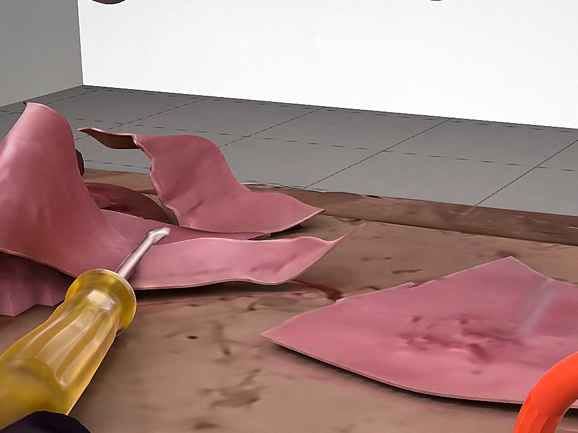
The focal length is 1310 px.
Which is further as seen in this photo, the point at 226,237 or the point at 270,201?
the point at 270,201

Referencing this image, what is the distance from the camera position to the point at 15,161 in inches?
18.96

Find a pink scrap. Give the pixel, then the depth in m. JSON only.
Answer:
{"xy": [209, 181], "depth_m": 0.575}

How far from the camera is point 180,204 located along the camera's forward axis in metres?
0.566

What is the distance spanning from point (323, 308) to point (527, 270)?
8.5 centimetres

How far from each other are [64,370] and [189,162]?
8.51 inches

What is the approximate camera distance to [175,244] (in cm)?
51.0

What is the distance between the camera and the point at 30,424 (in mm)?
341

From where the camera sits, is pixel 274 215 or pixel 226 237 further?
pixel 274 215

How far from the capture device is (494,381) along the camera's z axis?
394 mm

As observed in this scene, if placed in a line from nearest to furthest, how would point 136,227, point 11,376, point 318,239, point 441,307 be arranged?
point 11,376 < point 441,307 < point 318,239 < point 136,227

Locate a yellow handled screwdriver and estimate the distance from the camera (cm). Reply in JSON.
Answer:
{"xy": [74, 336], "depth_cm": 39.2}

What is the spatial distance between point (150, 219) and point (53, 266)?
0.108 meters

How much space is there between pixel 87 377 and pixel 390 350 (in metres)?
0.098

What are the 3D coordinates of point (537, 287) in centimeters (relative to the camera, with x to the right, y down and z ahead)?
(9.0, 2.6, 47.4)

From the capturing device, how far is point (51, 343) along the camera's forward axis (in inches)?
14.95

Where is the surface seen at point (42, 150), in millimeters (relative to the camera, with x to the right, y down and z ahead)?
(-92, -25, 490)

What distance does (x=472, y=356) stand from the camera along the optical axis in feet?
1.356

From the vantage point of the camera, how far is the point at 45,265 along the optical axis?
489mm
